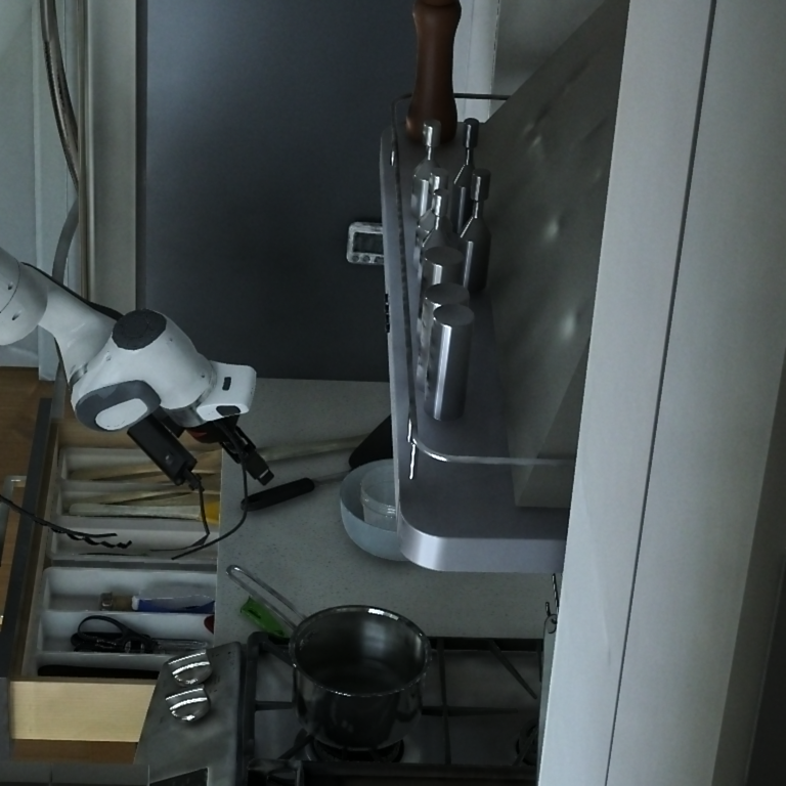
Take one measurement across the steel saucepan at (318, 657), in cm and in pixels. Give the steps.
Real size ~ 15.3 cm
Edges: (299, 722), (334, 607)
Size in pixels = sqrt((334 - 299)**2 + (722 - 607)**2) = 120 px
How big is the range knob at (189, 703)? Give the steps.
Real size ~ 5.3 cm
Edges: (170, 710), (209, 697)
Size in pixels = sqrt((209 - 170)**2 + (710 - 697)**2) = 41 px
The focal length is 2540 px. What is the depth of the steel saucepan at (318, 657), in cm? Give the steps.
Distance from the camera = focal length * real size / size in pixels = 2540 * 15.3 / 120 = 323.9 cm
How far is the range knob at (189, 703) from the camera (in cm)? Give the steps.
Distance from the camera = focal length * real size / size in pixels = 2540 * 5.3 / 41 = 328.3 cm
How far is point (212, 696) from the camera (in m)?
3.21
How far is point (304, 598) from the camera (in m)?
3.42
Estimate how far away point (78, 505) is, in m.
3.79
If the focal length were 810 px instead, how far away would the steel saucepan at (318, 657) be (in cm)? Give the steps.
Distance from the camera = focal length * real size / size in pixels = 810 * 15.3 / 120 = 103.3 cm
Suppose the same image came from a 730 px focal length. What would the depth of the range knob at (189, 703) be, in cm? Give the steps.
Distance from the camera = focal length * real size / size in pixels = 730 * 5.3 / 41 = 94.4 cm
